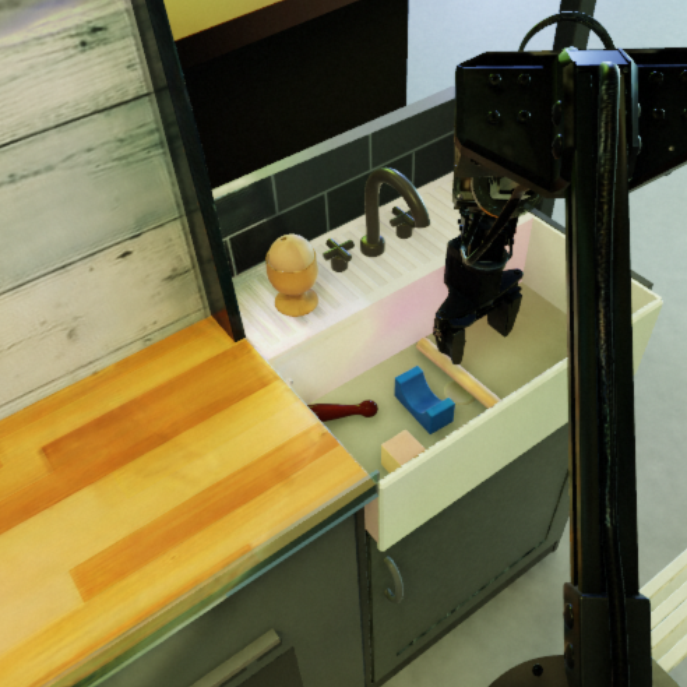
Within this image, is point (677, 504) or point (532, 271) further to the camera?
point (677, 504)

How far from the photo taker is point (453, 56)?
2193 millimetres

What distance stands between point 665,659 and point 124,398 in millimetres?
454

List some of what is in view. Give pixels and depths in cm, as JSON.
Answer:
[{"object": "wooden ball", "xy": [282, 252], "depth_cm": 64.7}, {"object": "light wooden rod", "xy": [458, 372], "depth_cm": 74.1}, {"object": "wooden egg cup", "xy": [291, 284], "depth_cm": 65.9}, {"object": "dark red bowling pin", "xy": [330, 412], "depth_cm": 71.2}, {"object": "blue block", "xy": [432, 420], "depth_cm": 69.0}]

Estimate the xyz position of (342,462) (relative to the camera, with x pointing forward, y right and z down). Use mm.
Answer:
(580, -1, 95)

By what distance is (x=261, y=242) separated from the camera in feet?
2.40

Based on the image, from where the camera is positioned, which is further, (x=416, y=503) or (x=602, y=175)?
(x=416, y=503)

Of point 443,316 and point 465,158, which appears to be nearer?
point 465,158

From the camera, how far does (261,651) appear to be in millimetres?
636

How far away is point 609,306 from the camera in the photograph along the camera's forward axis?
10.58 inches

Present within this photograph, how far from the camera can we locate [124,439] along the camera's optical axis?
605 mm

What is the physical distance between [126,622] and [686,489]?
0.96 meters

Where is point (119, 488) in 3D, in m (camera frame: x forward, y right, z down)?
(0.573, -0.177, 0.114)

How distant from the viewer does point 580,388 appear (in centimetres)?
26.7

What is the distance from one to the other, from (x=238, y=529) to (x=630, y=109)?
15.61 inches

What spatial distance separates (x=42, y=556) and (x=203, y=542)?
119 millimetres

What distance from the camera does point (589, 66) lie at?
0.924 feet

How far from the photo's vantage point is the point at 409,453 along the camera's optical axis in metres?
0.66
